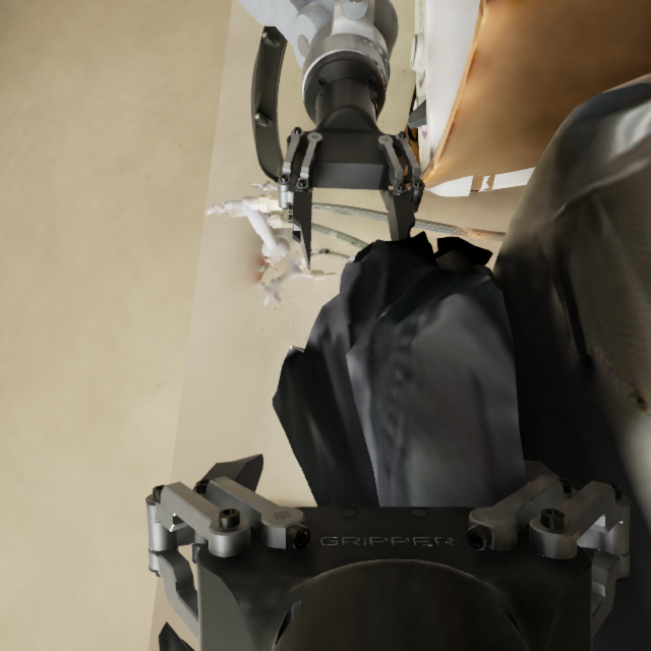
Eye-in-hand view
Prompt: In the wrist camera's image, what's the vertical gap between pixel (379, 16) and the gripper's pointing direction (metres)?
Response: up by 0.332 m

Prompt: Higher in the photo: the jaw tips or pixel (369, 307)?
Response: pixel (369, 307)

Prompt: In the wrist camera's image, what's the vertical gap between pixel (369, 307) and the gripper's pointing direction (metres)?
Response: up by 0.069 m

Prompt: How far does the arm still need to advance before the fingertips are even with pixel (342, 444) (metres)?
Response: about 0.033 m

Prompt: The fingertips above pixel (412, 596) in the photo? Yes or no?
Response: yes

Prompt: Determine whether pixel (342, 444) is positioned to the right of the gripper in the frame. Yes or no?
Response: no

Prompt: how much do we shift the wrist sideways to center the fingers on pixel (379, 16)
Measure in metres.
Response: right by 0.015 m

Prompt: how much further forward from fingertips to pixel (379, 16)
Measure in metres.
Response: about 0.215 m

